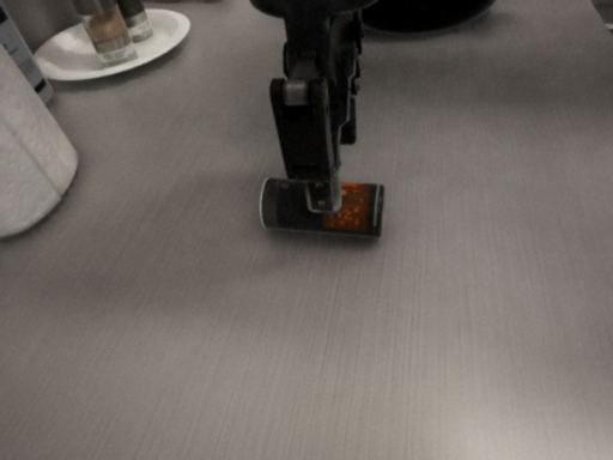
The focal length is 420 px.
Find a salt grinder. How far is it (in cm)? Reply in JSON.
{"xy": [109, 34], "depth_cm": 55.5}
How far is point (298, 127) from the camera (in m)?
0.202
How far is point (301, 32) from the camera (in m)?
0.199
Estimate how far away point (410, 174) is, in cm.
37.3
